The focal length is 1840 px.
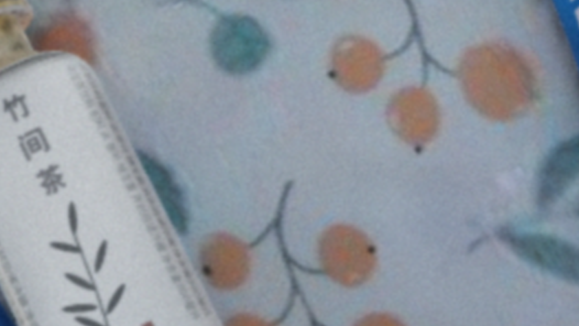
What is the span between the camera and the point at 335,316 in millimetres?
653

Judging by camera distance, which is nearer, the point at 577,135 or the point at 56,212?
the point at 56,212

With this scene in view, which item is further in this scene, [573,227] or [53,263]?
[573,227]

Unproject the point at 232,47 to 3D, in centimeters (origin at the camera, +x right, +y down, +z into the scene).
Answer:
(-2.1, -4.2, 67.3)

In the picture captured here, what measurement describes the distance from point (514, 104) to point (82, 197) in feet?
0.542

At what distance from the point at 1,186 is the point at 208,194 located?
0.088 meters

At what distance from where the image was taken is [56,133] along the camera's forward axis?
1.996 ft

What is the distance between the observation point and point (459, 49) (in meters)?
0.671

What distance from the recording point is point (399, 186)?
2.172ft

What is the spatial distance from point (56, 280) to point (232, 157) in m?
0.097

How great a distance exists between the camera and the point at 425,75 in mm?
670

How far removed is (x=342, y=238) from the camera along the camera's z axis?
25.93 inches

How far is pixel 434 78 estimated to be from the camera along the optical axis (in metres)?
0.669

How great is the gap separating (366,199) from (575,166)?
0.247ft

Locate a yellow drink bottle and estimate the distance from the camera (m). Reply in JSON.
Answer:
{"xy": [128, 276], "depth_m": 0.597}

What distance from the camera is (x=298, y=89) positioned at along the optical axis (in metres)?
0.670

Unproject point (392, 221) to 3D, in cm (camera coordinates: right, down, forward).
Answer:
(3.7, 2.1, 66.0)
